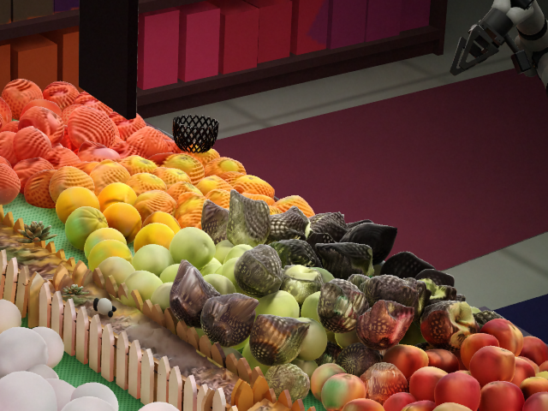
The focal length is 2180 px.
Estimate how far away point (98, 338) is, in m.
3.69
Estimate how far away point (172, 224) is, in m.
4.20
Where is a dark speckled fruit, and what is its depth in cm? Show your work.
Pixel: (259, 279)
Edge pixels: (248, 250), (269, 294)
Span in pixels = √((269 − 248)² + (294 − 250)²) = 49 px
Physical span ≈ 8.8 cm
Distance from the camera = focal length × physical span / span in pixels = 2180 × 8.8 / 49 = 391.5 cm
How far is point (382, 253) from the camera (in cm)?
407.7
